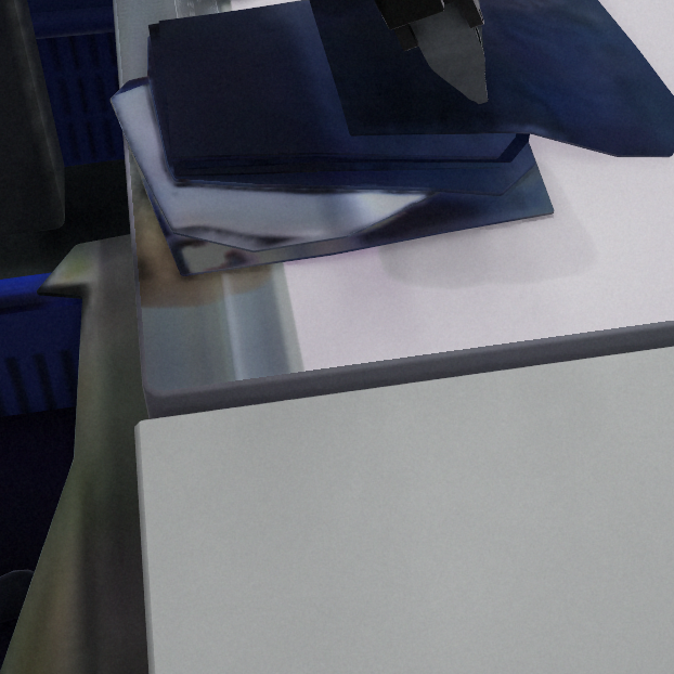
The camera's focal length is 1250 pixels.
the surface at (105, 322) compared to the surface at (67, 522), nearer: the surface at (67, 522)
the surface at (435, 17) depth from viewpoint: 21 in
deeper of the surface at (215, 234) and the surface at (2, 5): the surface at (2, 5)
